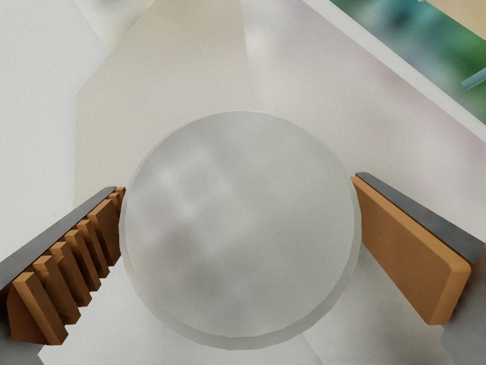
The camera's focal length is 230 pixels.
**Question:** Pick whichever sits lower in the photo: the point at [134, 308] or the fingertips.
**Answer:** the point at [134, 308]

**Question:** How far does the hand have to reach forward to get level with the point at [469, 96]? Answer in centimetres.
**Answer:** 5.4 cm

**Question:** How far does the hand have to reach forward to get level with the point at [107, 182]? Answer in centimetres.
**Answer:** 2.6 cm

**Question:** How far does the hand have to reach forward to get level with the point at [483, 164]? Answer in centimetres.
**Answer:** 2.8 cm

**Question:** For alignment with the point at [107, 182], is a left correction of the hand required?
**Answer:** yes

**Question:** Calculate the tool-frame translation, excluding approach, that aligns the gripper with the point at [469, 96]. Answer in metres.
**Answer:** right by 0.116 m and up by 0.029 m

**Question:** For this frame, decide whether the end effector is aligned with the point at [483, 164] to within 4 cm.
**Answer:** no

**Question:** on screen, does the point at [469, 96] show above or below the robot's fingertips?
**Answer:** above

